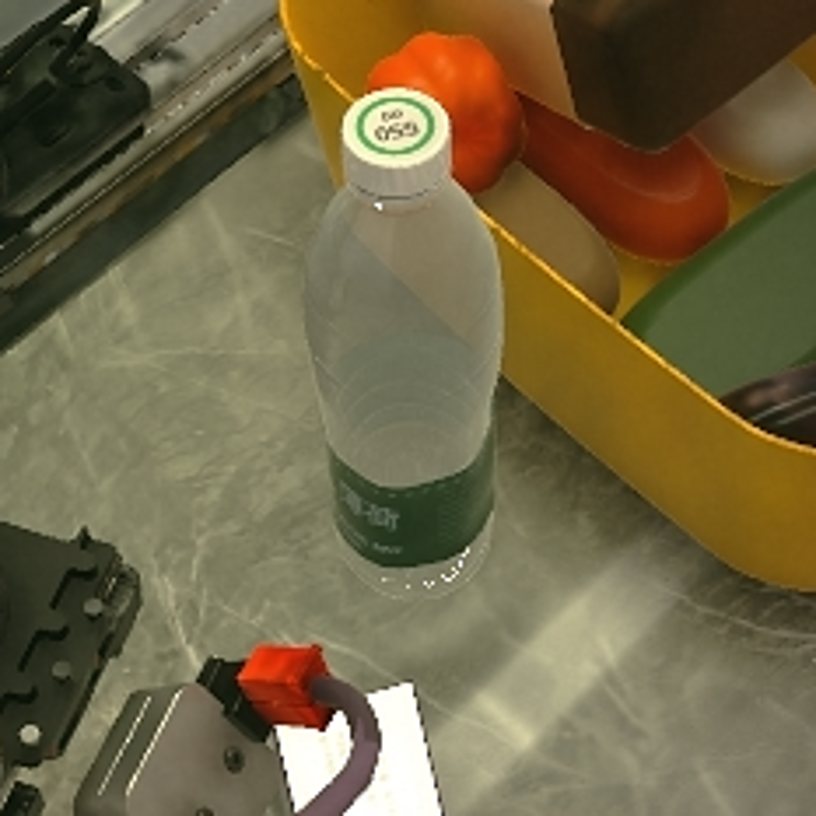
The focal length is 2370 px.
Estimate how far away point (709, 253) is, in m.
0.88
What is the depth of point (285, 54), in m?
1.02
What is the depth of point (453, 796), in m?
0.81
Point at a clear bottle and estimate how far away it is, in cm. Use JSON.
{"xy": [415, 453], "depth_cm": 76.4}
